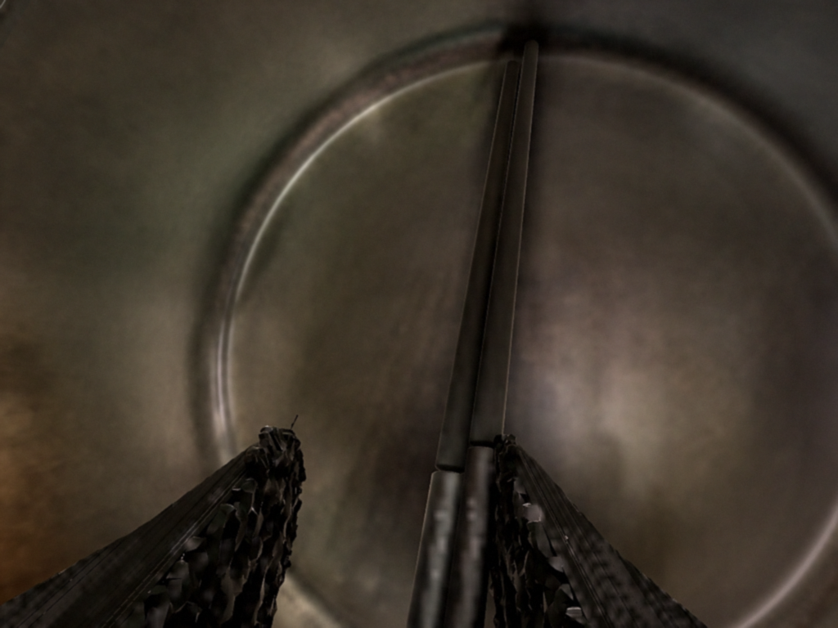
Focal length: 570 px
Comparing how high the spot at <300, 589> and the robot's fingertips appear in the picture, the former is lower.
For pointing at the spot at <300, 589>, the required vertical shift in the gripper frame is down.
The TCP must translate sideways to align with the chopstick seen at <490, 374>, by 1.7 centimetres to the right.
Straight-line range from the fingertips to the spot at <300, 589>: 7.7 centimetres.
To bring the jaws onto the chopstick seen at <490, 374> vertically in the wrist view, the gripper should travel 1.2 centimetres up.
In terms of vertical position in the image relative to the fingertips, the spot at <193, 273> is further up.
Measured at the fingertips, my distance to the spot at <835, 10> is 11.5 centimetres.
